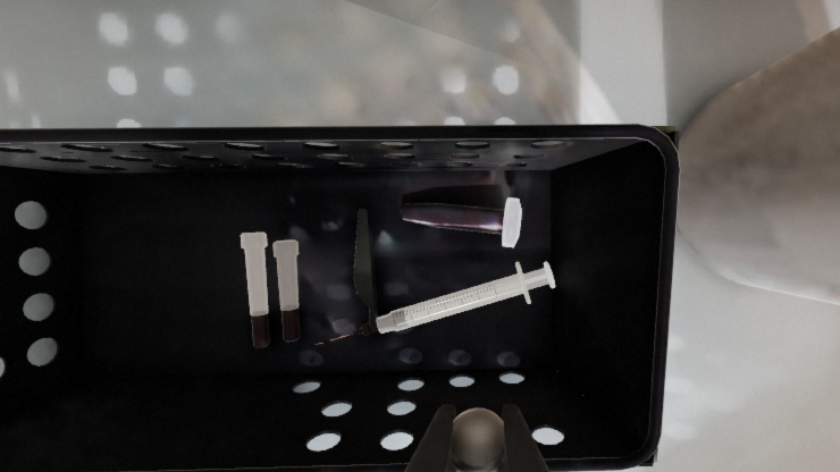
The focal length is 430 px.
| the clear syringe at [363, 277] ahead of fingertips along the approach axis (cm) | 11.5 |
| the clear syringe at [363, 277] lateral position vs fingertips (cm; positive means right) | -5.8 |
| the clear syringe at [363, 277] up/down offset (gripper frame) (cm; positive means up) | -3.6 |
